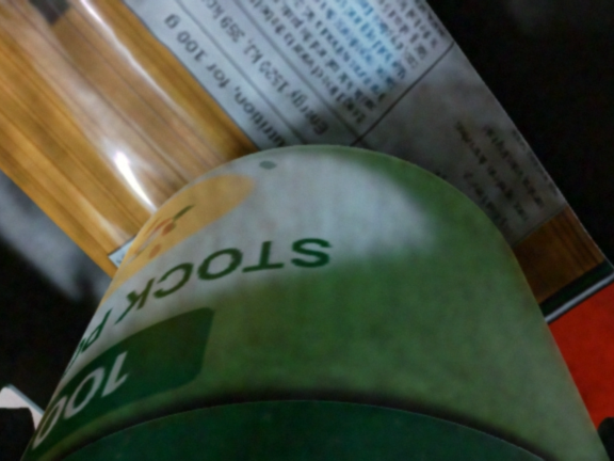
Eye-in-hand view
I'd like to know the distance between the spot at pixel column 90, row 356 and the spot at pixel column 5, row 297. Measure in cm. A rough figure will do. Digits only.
11
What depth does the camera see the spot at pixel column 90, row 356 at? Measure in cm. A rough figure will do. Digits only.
8
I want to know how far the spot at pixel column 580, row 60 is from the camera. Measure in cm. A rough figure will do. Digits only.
15
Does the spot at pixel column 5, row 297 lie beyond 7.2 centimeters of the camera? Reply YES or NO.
YES
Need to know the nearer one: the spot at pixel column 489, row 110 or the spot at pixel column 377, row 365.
spot at pixel column 377, row 365
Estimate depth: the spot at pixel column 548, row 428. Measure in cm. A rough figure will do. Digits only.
6
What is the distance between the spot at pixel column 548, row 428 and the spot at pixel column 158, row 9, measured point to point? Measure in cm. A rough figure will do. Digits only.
9
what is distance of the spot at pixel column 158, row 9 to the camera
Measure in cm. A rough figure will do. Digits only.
12
